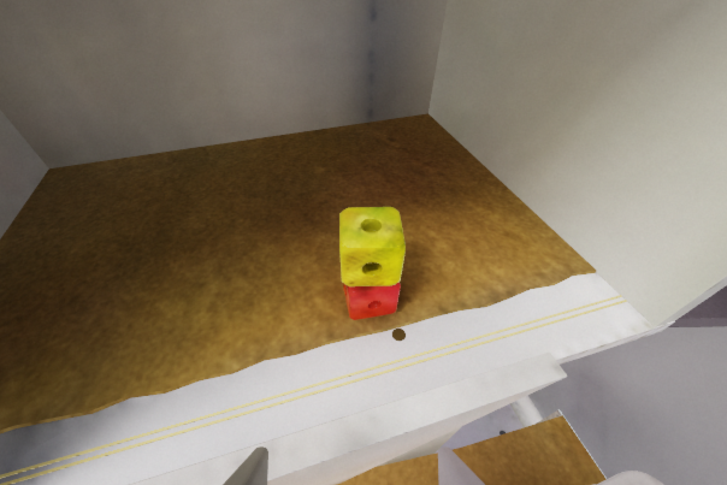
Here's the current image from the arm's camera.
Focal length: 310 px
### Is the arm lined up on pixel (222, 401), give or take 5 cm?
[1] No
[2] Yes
[1]

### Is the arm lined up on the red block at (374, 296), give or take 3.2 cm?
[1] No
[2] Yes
[1]

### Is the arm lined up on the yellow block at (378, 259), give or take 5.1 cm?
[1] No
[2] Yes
[1]

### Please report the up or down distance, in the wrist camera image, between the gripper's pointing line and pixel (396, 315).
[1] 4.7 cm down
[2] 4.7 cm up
[2]

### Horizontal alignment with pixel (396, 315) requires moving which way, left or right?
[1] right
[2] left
[1]

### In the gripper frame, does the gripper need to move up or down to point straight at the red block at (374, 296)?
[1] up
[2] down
[1]

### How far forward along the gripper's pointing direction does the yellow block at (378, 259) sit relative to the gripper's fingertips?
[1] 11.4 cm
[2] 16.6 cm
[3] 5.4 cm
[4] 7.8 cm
[3]

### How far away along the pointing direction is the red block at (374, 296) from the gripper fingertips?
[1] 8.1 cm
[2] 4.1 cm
[1]

